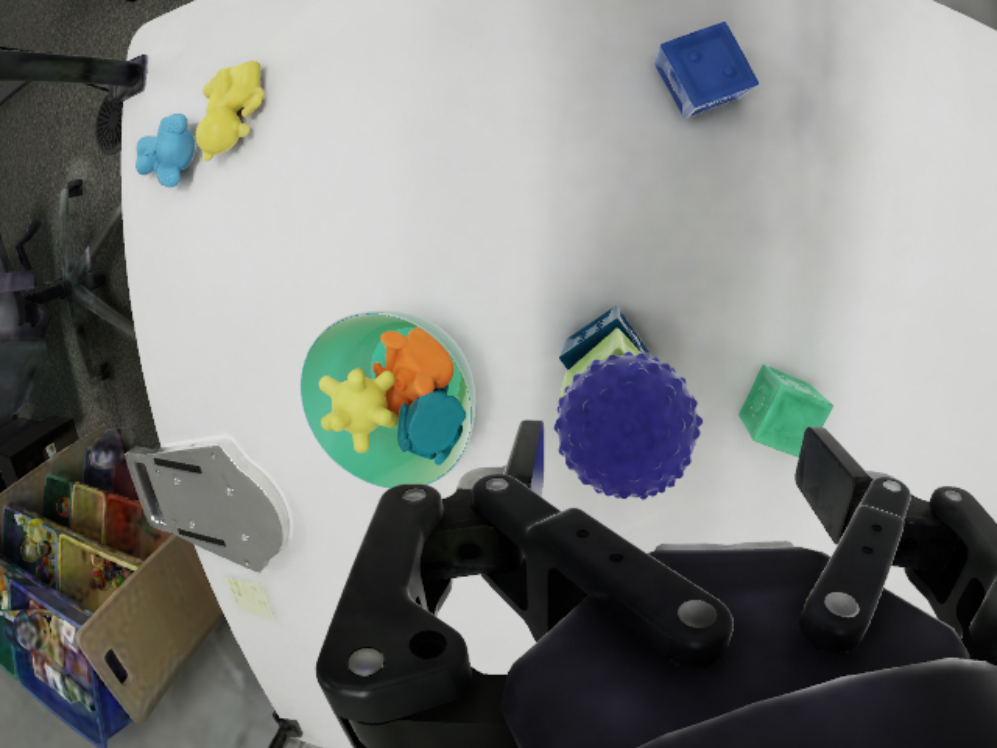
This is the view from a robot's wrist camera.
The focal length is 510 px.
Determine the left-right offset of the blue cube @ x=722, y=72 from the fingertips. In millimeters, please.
The left/right gap between the gripper fingers and the blue cube @ x=722, y=72 measures 67 millimeters right.
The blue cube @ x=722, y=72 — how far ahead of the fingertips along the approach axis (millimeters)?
Only counting the approach direction, the blue cube @ x=722, y=72 is forward of the fingertip plane by 210 millimeters.
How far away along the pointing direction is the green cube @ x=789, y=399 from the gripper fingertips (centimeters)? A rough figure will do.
Measured along the approach axis, the fingertips are short of the green cube @ x=789, y=399 by 21 centimeters.
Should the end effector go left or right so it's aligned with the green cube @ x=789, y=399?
The side of the gripper that the green cube @ x=789, y=399 is on is the right.
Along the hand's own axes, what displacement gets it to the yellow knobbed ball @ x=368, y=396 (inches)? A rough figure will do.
In the end effector's frame, the offset from the fingertips to the yellow knobbed ball @ x=368, y=396 is 8 inches left, 3 inches down and 8 inches forward.
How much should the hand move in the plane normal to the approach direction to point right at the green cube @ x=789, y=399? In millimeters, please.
The alignment correction needed for the green cube @ x=789, y=399 in the tool frame is 137 millimeters right and 69 millimeters down.
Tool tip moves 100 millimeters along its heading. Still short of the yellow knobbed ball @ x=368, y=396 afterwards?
yes
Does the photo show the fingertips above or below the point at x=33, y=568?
In the photo, the fingertips are above the point at x=33, y=568.
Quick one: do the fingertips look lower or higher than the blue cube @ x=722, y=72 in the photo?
The fingertips are lower in the photo.
